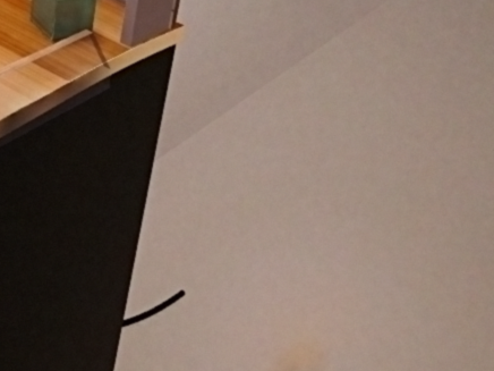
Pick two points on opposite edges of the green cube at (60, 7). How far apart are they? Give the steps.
Actual size ≈ 4.1 cm
Edge pixels: (30, 7), (94, 7)
Size in pixels = 94 − 30 = 64 px
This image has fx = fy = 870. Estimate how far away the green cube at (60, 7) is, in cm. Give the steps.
Depth = focal length × actual size / size in pixels = 870 × 4.1 / 64 = 55.7 cm
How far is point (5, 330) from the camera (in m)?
0.553
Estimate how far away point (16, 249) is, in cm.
52.2
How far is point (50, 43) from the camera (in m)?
0.529
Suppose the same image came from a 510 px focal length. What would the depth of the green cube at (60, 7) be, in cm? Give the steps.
Depth = focal length × actual size / size in pixels = 510 × 4.1 / 64 = 32.7 cm
